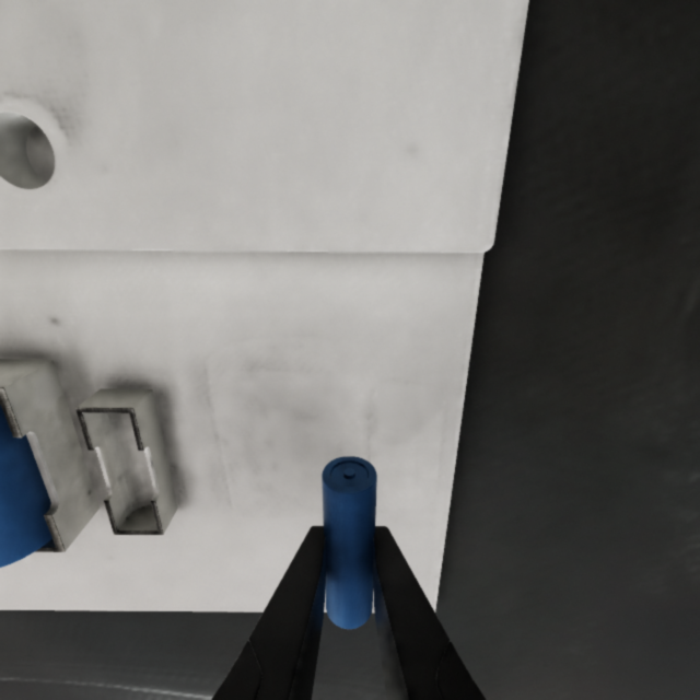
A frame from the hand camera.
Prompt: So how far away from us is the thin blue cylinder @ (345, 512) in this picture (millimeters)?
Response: 94 millimeters

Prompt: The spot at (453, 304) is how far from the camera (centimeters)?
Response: 12.3 centimeters

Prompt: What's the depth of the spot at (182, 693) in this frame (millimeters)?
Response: 215 millimeters

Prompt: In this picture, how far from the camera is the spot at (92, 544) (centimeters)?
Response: 16.4 centimeters

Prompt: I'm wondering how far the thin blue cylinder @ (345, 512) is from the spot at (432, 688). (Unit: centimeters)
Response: 3.7 centimeters

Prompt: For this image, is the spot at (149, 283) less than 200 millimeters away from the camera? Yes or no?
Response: yes

